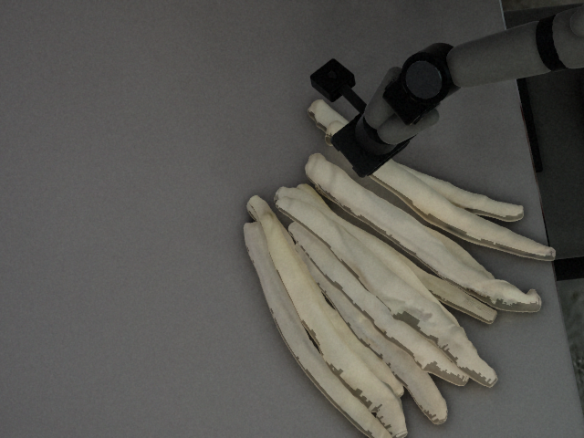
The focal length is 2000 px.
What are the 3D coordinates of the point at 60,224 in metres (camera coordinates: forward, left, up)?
(2.599, 0.300, -0.008)

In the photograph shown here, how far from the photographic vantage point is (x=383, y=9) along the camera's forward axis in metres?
2.734

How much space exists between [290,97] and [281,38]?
3.60 inches

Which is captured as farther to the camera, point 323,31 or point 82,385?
point 323,31

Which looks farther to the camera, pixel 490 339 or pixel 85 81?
pixel 85 81

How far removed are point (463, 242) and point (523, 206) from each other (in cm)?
9.5

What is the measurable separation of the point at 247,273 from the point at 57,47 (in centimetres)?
42.5

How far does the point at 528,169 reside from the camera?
2.626 metres

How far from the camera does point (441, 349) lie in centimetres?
247.8

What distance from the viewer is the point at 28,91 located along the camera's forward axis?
2.685 meters

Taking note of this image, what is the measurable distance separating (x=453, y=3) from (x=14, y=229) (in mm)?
673

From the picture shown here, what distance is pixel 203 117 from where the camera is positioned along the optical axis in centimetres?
266.5

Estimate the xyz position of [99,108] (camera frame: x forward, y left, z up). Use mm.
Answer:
(2673, 256, 148)

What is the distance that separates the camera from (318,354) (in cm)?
249.0

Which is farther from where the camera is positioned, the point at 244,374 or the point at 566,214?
the point at 566,214

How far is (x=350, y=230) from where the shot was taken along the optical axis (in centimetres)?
254.6

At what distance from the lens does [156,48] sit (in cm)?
271.2

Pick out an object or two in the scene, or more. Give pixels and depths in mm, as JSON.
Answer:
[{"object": "white dough rope", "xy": [443, 370], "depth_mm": 2477}]
